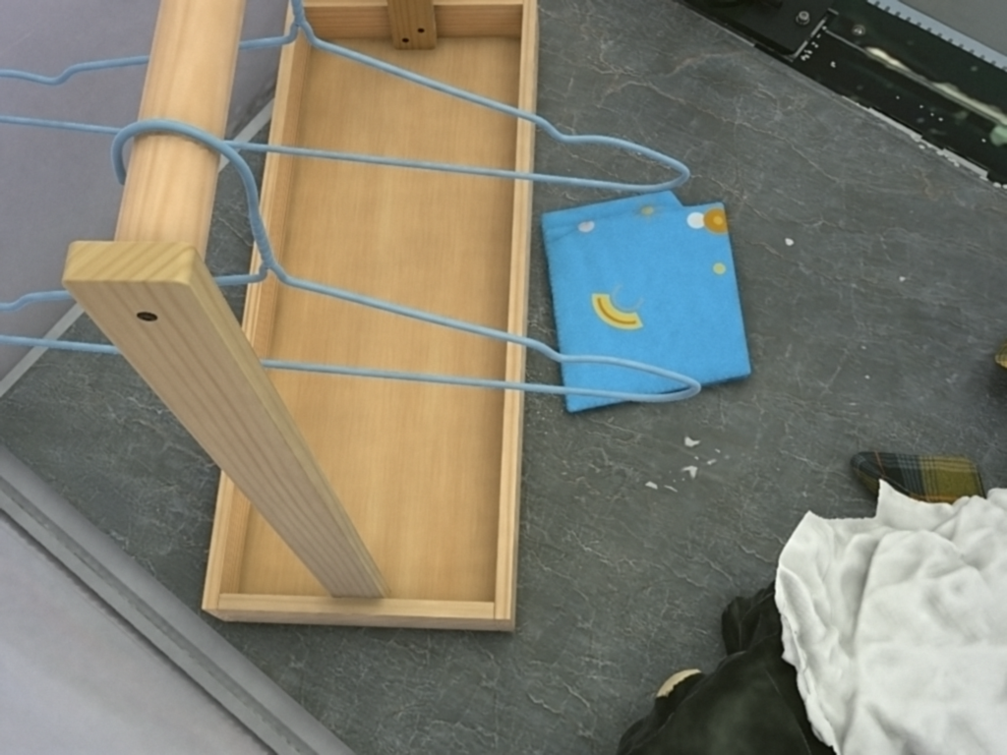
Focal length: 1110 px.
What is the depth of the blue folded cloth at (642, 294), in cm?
94.2
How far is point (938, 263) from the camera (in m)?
0.949
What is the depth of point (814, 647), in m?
0.700
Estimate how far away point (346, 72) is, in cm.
105.5
